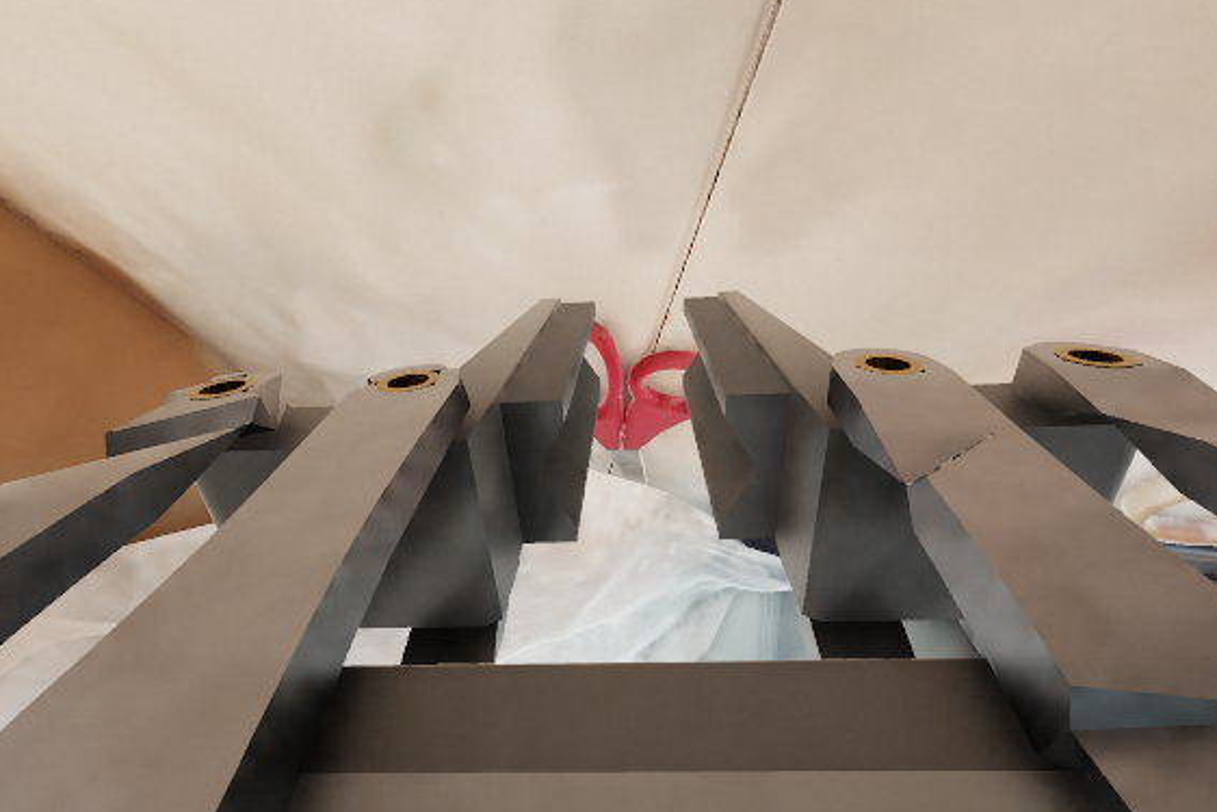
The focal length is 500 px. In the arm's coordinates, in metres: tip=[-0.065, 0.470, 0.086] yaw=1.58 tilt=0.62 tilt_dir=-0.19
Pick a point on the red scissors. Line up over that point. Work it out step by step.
Red scissors: at (637, 431)
Going straight down, the gripper lands at: (660, 206)
Offset right in the image ≈ -0.009 m
Offset up in the image ≈ -0.114 m
Image right, in the arm's axes = (cos(yaw), sin(yaw)) = (cos(1.58), sin(1.58)) = (-0.009, 1.000)
Image up, in the arm's axes = (-sin(yaw), cos(yaw)) = (-1.000, -0.009)
Move = offset right × image right + offset up × image up = -0.009 × (-0.009, 1.000) + (-0.114) × (-1.000, -0.009) = (0.114, -0.008) m
Goal = tip + move = (-0.065, 0.470) + (0.114, -0.008) = (0.049, 0.462) m
Distance to move = √(0.114² + (-0.008)²) = 0.114 m
Lined up already (within 0.02 m)? 0.114 ≥ 0.02, so no
